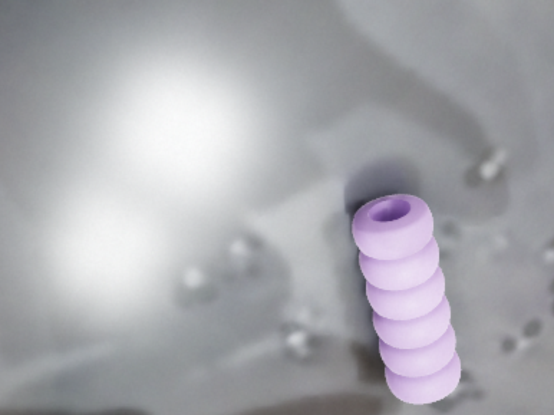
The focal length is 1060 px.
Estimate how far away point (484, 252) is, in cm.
20.2
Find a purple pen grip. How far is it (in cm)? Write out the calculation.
Pixel: (408, 326)
Edges: (387, 196), (426, 403)
Size in pixels = sqrt((426 - 387)**2 + (403 - 196)**2) = 211 px
Real size ~ 3.9 cm
Distance from the camera = focal length * real size / size in pixels = 1060 * 3.9 / 211 = 19.6 cm
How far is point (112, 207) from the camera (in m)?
0.178
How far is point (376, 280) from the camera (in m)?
0.183
